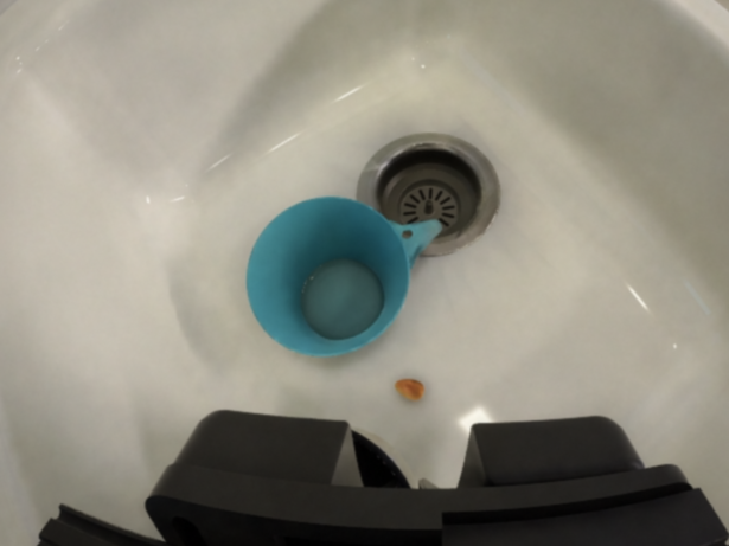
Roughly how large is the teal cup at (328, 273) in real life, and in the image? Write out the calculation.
Real span: about 9.6 cm
Opposite edges: (290, 350), (364, 203)
Apparent span = sqrt((364 - 290)^2 + (350 - 203)^2) = 165 px
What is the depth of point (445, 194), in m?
0.360
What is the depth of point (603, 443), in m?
0.042
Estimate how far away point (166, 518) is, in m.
0.032
